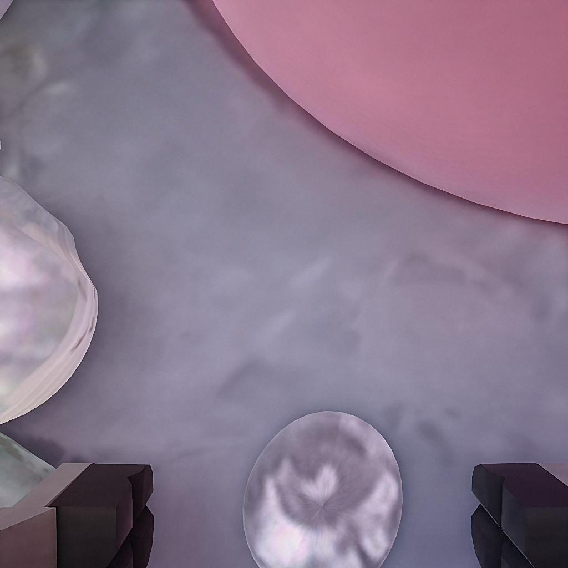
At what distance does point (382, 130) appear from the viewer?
0.088 metres

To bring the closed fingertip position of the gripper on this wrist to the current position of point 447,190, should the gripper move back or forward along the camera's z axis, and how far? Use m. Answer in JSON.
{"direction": "forward", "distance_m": 0.020}

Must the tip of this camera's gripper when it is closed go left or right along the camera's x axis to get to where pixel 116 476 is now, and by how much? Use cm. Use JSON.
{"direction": "left", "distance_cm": 3.2}

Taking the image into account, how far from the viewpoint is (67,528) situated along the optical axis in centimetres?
6.2

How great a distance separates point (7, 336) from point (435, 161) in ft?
0.266

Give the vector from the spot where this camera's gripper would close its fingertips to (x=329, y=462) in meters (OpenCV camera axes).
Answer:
(0.004, -0.003, 0.008)

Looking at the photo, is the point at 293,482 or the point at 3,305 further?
the point at 293,482

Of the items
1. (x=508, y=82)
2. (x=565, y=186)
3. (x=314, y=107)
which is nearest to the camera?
(x=508, y=82)

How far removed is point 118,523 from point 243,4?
0.092 metres

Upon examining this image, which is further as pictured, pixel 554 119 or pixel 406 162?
pixel 406 162

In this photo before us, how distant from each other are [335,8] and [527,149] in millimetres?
37

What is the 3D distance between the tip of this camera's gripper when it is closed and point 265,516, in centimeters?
1.4

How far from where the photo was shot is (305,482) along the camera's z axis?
8.9 centimetres

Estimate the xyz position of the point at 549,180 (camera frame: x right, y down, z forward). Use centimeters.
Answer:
(4.7, -1.8, 7.9)

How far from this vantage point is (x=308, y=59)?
83mm

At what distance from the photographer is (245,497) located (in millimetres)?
92

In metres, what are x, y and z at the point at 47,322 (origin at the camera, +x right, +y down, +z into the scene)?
(-0.037, 0.006, 0.071)

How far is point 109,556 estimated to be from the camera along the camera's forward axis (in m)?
0.062

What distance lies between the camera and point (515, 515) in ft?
0.213

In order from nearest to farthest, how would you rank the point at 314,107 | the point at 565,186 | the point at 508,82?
the point at 508,82, the point at 565,186, the point at 314,107

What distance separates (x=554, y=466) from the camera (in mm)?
75

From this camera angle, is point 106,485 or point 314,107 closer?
point 106,485

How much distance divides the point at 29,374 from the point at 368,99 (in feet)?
0.244

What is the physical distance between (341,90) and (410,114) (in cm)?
1.5

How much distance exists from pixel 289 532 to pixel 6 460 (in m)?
0.055

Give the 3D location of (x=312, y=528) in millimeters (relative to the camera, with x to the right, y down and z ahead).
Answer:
(6, 48, 88)

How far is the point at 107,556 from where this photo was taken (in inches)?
2.45
